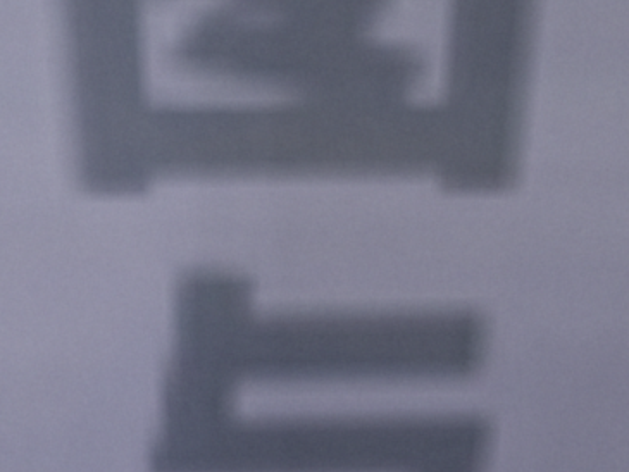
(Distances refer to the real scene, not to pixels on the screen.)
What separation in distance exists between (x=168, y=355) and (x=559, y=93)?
0.051 feet

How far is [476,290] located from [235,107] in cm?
1.0

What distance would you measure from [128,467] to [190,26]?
0.053ft

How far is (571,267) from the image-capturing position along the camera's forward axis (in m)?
0.03

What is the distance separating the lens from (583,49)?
2.7 centimetres

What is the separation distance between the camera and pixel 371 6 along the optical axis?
26mm

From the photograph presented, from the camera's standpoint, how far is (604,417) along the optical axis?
3.2 centimetres

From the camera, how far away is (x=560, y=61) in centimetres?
2.7

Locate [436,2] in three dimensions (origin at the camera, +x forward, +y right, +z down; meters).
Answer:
(0.026, 0.004, -0.007)

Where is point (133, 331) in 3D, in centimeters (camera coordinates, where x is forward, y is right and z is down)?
(3.0, -0.6, 0.3)

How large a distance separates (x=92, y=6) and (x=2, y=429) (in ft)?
0.05

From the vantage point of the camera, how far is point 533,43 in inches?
1.05

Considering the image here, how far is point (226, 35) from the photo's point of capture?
0.03m

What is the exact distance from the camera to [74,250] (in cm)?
2.8

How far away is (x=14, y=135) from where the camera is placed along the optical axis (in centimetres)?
2.7

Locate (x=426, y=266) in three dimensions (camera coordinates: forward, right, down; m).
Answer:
(0.029, 0.004, 0.001)
